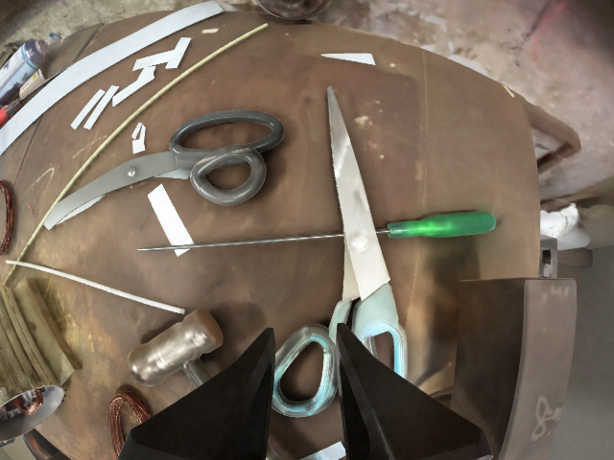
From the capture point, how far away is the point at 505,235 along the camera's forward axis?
185 millimetres

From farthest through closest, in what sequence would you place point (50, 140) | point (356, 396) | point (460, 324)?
point (50, 140)
point (460, 324)
point (356, 396)

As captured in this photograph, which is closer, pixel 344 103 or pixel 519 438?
pixel 519 438

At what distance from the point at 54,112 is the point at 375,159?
1.294 ft

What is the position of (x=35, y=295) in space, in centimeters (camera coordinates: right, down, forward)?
(-26.9, 6.5, 15.8)

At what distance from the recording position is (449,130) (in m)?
0.202

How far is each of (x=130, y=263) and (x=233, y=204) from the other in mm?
98

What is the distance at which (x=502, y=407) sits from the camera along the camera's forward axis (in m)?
0.083

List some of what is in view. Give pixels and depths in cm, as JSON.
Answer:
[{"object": "dark grey scissors", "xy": [69, 206], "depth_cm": 17.9}, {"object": "long white strip", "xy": [58, 91], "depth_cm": 21.2}, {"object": "white paper strip", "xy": [173, 225], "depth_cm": 18.3}, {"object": "copper wire coil", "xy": [144, 412], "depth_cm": 14.5}, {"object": "hammer", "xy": [148, 361], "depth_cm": 13.6}, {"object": "green-handled screwdriver", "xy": [441, 224], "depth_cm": 16.7}]

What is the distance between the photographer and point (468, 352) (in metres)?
0.123

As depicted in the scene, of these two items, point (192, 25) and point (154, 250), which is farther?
point (192, 25)

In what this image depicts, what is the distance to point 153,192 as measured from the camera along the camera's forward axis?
0.615 feet

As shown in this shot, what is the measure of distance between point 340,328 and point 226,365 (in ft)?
0.370

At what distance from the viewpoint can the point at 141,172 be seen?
183mm

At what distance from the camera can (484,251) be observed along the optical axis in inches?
7.18

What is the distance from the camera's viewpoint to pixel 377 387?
54 millimetres

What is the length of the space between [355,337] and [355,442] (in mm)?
39

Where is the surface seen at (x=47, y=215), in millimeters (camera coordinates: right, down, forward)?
(-263, -15, 178)
